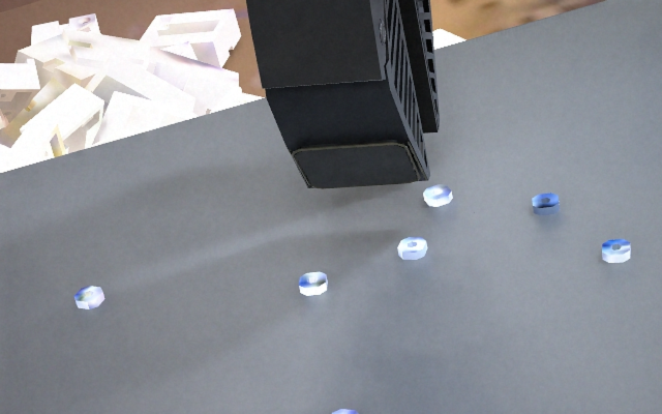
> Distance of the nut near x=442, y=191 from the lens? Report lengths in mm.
About 435 millimetres.
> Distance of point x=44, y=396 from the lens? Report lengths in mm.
About 396 millimetres.
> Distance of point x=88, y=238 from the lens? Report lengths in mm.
About 448 millimetres.
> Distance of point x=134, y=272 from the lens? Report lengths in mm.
About 431 millimetres.
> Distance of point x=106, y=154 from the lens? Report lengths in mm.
About 481 millimetres.
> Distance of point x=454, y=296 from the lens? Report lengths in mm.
About 403 millimetres.
